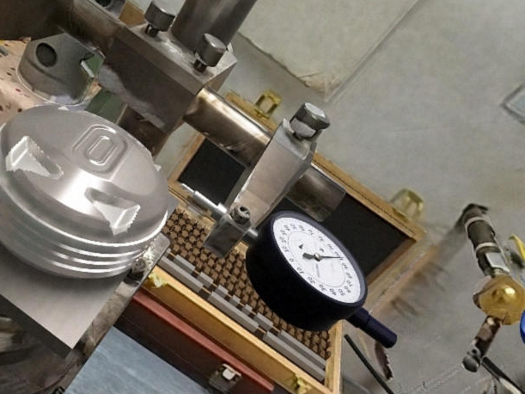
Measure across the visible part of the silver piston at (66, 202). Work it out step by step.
True size ~ 7.3 cm
Edge pixels: (34, 267), (108, 120)
Size in the image = sqrt((108 - 34)**2 + (267 - 120)**2) = 165 px
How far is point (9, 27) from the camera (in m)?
0.27
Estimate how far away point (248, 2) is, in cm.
30.8
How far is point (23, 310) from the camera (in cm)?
18.4
